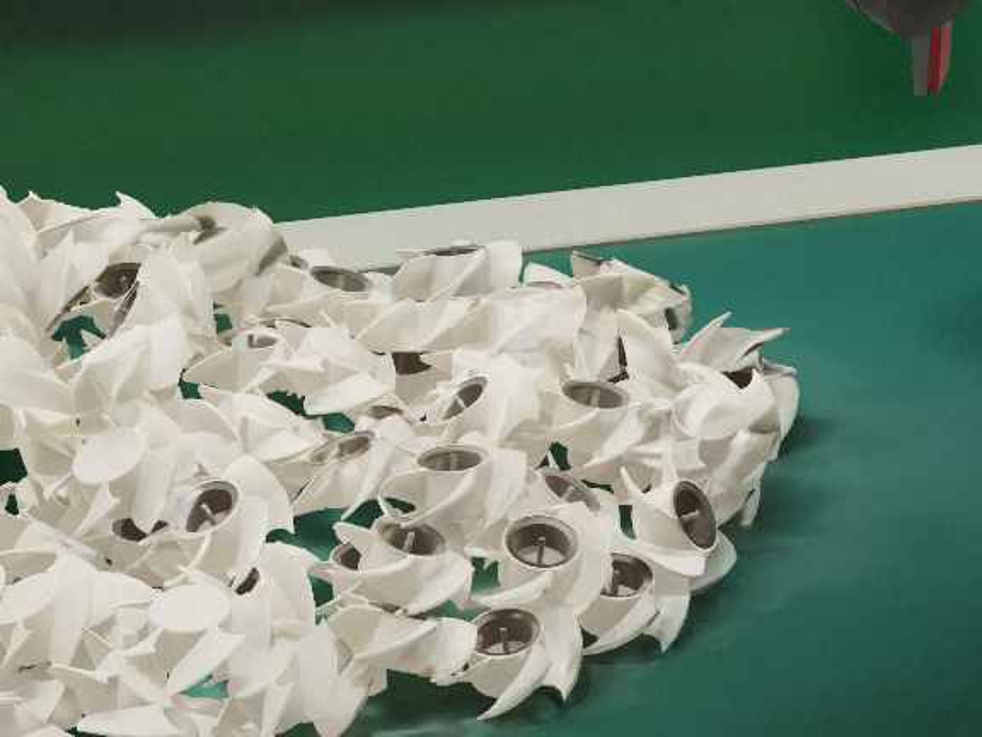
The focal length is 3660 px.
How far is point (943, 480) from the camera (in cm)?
119.8
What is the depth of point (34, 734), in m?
1.03
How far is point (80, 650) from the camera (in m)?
1.07
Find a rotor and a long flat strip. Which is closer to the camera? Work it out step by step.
Rotor: at (486, 481), depth ≈ 111.8 cm
Long flat strip: at (761, 202), depth ≈ 135.4 cm
Compare the depths: 111.8 < 135.4
Answer: rotor
